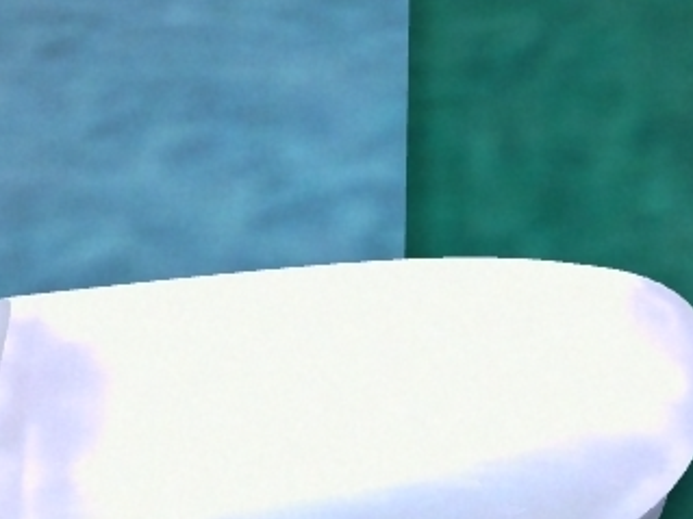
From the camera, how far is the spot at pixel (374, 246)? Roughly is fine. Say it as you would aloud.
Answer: fifty-nine centimetres
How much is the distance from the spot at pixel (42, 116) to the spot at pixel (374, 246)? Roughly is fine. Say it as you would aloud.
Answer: six centimetres
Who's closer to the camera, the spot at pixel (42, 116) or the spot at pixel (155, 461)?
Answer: the spot at pixel (155, 461)
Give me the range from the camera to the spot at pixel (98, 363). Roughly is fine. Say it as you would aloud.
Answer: fifty-four centimetres
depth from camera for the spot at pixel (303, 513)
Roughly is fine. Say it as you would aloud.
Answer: fifty-two centimetres
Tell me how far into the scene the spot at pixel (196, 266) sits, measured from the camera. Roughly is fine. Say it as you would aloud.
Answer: fifty-nine centimetres
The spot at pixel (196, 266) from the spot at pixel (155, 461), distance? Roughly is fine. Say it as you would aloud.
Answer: seven centimetres
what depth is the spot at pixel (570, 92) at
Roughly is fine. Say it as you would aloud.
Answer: sixty-one centimetres
